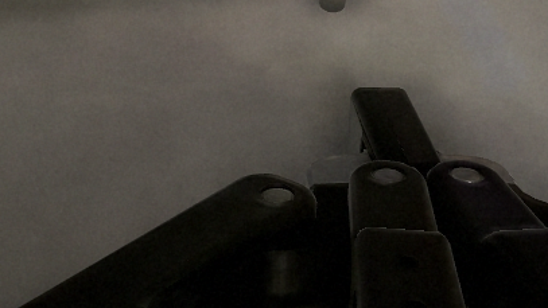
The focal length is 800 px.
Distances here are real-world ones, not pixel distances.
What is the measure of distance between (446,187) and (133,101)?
8.6 cm

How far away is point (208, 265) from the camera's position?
0.11 meters

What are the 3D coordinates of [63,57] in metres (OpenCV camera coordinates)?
(-0.051, -0.024, 0.191)

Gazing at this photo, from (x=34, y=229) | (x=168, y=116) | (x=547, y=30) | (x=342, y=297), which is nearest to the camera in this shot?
(x=342, y=297)

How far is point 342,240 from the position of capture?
0.12 m

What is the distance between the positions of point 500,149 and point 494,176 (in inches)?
2.30

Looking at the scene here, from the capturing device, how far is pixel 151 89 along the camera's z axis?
0.19 metres

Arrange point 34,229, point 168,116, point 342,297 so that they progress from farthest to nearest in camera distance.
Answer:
1. point 168,116
2. point 34,229
3. point 342,297

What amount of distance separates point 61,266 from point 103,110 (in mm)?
41

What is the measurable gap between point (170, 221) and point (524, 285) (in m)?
0.05

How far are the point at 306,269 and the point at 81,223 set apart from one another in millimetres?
62

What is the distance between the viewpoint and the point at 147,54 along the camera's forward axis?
194 mm

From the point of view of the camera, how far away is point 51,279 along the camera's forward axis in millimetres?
156

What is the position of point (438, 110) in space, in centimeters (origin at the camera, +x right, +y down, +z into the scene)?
(3.9, -1.0, 18.9)

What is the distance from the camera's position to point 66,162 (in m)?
0.17

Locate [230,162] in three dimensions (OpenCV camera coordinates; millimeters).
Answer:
(-10, 2, 176)

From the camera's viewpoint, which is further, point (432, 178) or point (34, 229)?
point (34, 229)

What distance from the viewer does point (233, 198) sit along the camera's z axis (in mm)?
119

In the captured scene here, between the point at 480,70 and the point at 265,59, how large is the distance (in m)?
0.05

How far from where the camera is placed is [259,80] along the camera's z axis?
191 mm

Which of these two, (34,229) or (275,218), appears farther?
(34,229)

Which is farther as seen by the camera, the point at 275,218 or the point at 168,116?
the point at 168,116

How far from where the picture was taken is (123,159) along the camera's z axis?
0.573 feet
